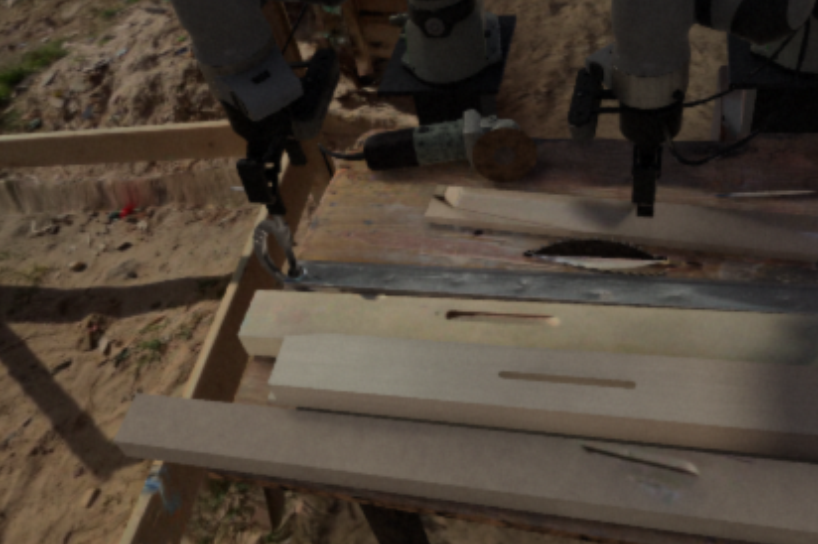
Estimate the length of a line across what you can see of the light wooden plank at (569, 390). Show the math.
Actual size ≈ 9.6 cm
Edges: (565, 434), (573, 349)
Size in the image = √((573 − 565)² + (434 − 349)²) = 85 px
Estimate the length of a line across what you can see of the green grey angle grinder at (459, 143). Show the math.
Actual size ≈ 27.5 cm
Edges: (371, 135), (537, 151)
Size in the image = √((537 − 371)² + (151 − 135)²) = 167 px
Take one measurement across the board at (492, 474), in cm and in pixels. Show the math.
Actual size ≈ 8.3 cm
Edges: (488, 505), (498, 431)
Size in the image = √((498 − 488)² + (505 − 431)²) = 75 px
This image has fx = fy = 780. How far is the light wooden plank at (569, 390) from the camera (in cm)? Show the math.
Distance = focal length × actual size / size in the image = 780 × 9.6 / 85 = 88.1 cm
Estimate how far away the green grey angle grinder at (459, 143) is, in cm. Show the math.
Distance = focal length × actual size / size in the image = 780 × 27.5 / 167 = 128.4 cm
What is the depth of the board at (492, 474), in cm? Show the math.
Distance = focal length × actual size / size in the image = 780 × 8.3 / 75 = 86.3 cm
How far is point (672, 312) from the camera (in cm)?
94.9
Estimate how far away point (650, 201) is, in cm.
99.6
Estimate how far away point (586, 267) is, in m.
1.085
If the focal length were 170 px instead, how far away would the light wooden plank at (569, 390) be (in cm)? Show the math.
Distance = focal length × actual size / size in the image = 170 × 9.6 / 85 = 19.2 cm
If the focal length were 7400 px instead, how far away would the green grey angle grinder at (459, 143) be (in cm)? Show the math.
Distance = focal length × actual size / size in the image = 7400 × 27.5 / 167 = 1218.6 cm
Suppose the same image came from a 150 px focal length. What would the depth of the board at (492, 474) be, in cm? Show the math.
Distance = focal length × actual size / size in the image = 150 × 8.3 / 75 = 16.6 cm
